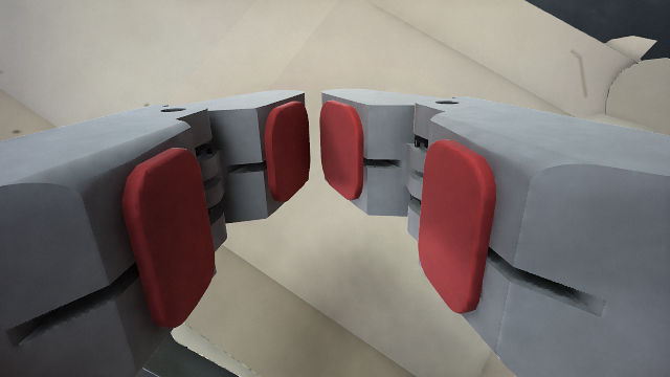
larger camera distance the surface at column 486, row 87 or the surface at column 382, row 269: The surface at column 486, row 87
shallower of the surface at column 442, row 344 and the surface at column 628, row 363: The surface at column 628, row 363
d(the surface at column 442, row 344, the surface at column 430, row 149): 205mm
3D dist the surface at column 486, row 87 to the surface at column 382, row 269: 172mm
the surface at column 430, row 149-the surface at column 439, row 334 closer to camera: The surface at column 430, row 149
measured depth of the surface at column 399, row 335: 232mm
